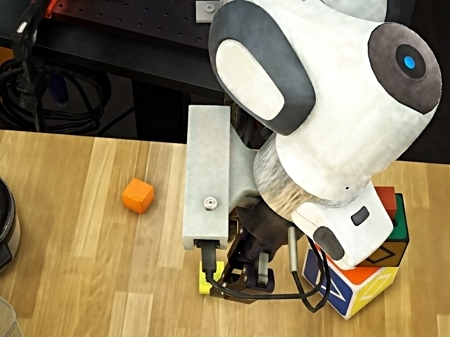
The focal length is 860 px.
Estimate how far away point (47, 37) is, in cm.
104.0
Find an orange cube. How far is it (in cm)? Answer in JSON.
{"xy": [139, 192], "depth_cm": 94.1}
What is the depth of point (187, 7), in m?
1.05
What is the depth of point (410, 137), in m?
0.63
